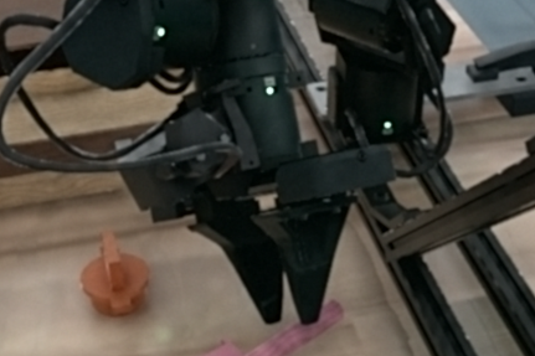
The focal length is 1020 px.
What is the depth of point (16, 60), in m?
0.945
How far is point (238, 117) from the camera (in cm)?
56.9
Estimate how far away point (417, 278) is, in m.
0.668
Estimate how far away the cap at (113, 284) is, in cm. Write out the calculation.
Real size ≈ 4.5 cm
Endpoints: (100, 313), (128, 254)
Apparent size = √((128 - 100)² + (313 - 254)²) = 65 px
Depth = focal length · real size / apparent size = 1020 · 4.5 / 65 = 70.6 cm
